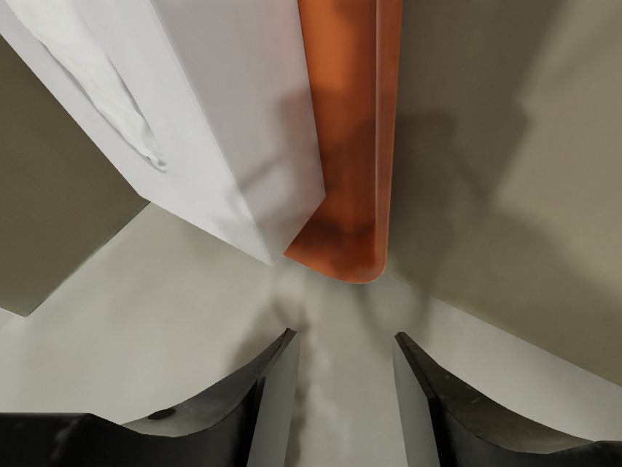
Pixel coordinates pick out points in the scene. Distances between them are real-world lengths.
What's the length of the vector from the spot at pixel [208, 154] to the spot at pixel [323, 166]? Reply in plain English.
As the crow flies, the spot at pixel [208, 154] to the spot at pixel [323, 166] is 8.5 centimeters.

What's the as-the-crow-flies distance from the spot at pixel [371, 289] to the spot at pixel [119, 232]? Reply in plain English.
In the real scene, the spot at pixel [371, 289] and the spot at pixel [119, 232] are separated by 24.9 centimeters, point to point.

Where along the depth axis is the spot at pixel [119, 232], counting from the camera? Reply in plain English.
Along the camera's viewing axis, the spot at pixel [119, 232] is 33.4 centimeters out.

